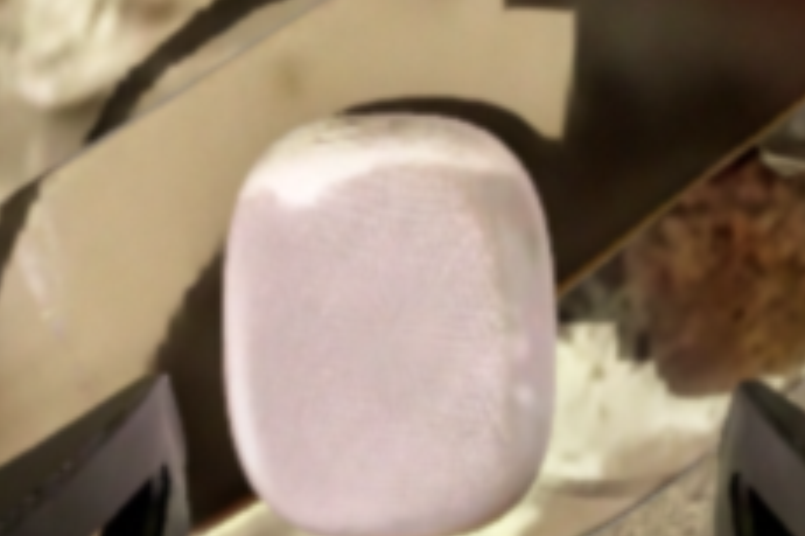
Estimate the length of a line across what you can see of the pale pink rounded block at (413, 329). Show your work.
Physical size ≈ 4.7 cm
Edge pixels: (224, 329), (556, 329)
Size in pixels = 556 - 224 = 332 px
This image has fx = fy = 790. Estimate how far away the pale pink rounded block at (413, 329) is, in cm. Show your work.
Distance = focal length × physical size / size in pixels = 790 × 4.7 / 332 = 11.2 cm
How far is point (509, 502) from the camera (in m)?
0.105
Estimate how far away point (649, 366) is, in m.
0.281
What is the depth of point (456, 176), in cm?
11.0
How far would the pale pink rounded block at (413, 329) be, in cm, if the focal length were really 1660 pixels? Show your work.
Distance = focal length × physical size / size in pixels = 1660 × 4.7 / 332 = 23.5 cm
